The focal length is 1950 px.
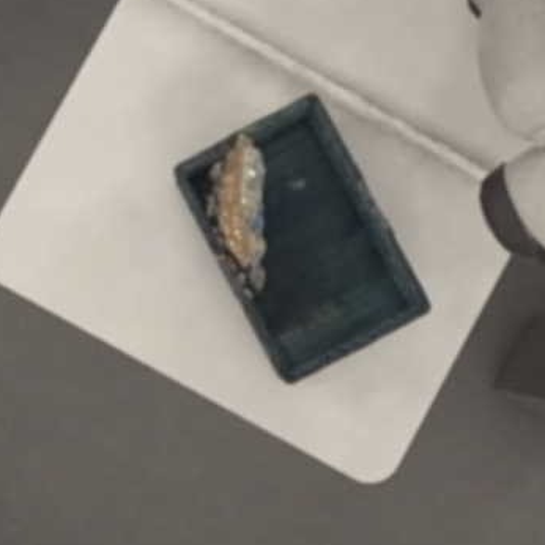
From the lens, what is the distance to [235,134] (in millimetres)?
2350

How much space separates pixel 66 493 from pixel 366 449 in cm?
87.4

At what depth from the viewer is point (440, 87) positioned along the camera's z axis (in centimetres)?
252.7

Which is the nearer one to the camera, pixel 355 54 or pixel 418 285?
pixel 418 285

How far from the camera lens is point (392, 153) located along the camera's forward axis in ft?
8.275

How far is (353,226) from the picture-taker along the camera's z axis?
251.2 cm

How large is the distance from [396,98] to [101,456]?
999 millimetres

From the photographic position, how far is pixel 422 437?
10.709 feet

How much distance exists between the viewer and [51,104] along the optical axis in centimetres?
325.9

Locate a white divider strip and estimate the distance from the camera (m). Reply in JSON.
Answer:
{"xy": [232, 33], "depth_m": 2.490}

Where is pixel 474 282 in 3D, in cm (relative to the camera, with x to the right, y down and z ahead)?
(26.1, 1.3, 252.1)

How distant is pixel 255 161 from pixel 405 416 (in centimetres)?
41.1

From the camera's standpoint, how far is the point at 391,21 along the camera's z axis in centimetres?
252.7

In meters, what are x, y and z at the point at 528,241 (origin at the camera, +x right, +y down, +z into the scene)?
(0.266, -0.032, 2.030)

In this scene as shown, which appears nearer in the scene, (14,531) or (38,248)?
(38,248)

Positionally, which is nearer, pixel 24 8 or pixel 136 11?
pixel 136 11

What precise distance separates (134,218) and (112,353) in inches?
30.48

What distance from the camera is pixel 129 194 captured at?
2.510 metres
